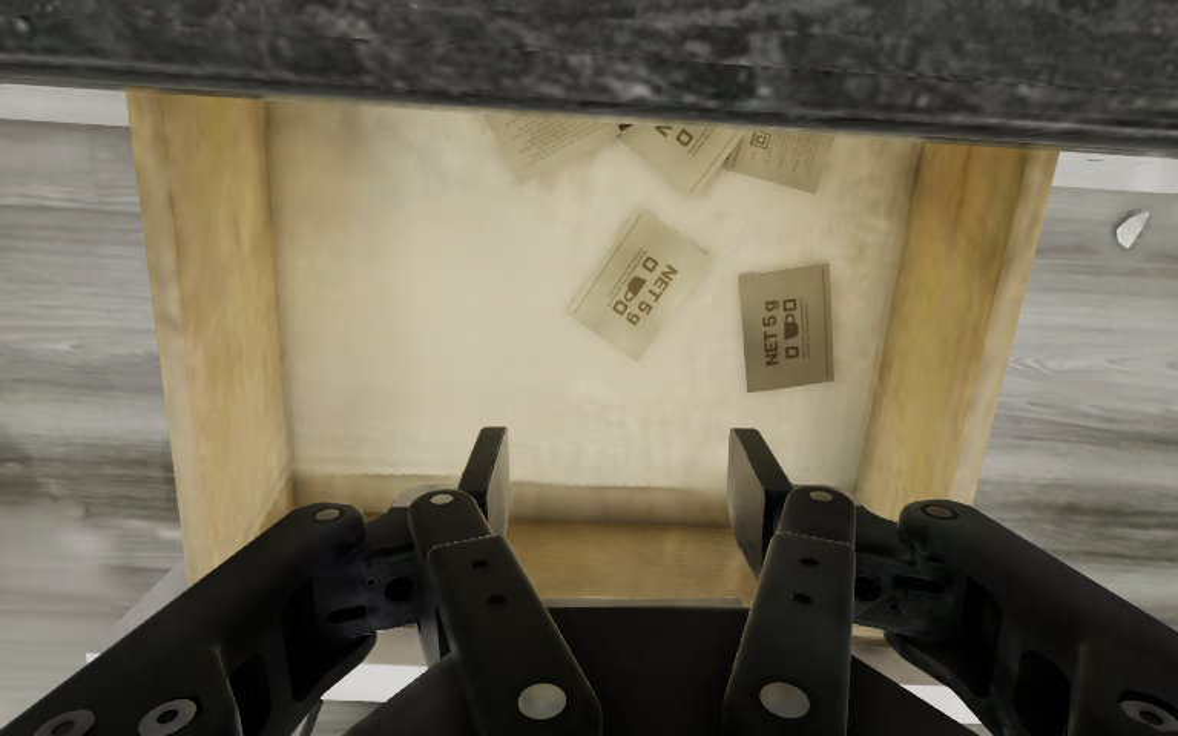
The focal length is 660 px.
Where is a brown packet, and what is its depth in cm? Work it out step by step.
Position in the image: (804, 350)
Edge pixels: (783, 270), (792, 387)
Apparent span = sqrt((792 - 783)**2 + (387 - 270)**2) = 117 px
True span ~ 6.2 cm
Depth = focal length * true span / apparent span = 660 * 6.2 / 117 = 35.0 cm
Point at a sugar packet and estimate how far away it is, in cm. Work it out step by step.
Position in the image: (646, 272)
Edge pixels: (601, 338), (674, 233)
Apparent span = sqrt((674 - 601)**2 + (338 - 233)**2) = 128 px
True span ~ 6.4 cm
Depth = focal length * true span / apparent span = 660 * 6.4 / 128 = 33.0 cm
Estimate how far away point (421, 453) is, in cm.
35.4
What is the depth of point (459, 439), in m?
0.352
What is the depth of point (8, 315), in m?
1.053
